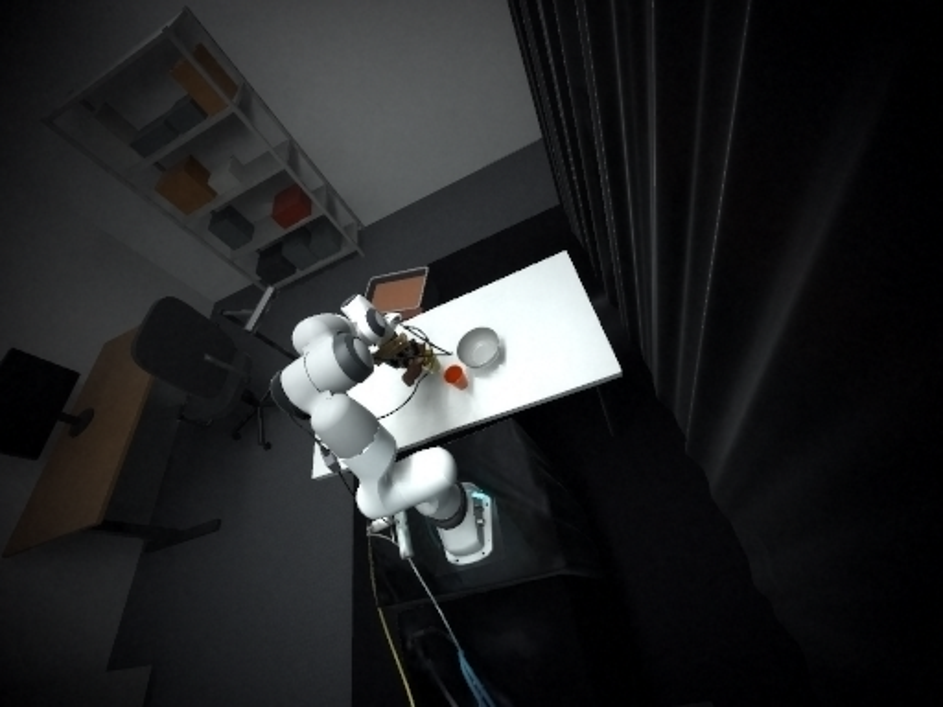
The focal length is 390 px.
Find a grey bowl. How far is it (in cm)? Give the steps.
Position in the image: (470, 352)
Edge pixels: (456, 347), (500, 347)
Apparent size = 500 − 456 = 44 px
True size ≈ 17.0 cm
Distance = focal length × true size ÷ apparent size = 390 × 17.0 ÷ 44 = 150.7 cm
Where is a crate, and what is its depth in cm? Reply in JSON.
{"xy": [428, 286], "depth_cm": 268.6}
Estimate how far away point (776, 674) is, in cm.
130.7
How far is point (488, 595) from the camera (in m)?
1.101
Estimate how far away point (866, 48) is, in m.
0.370
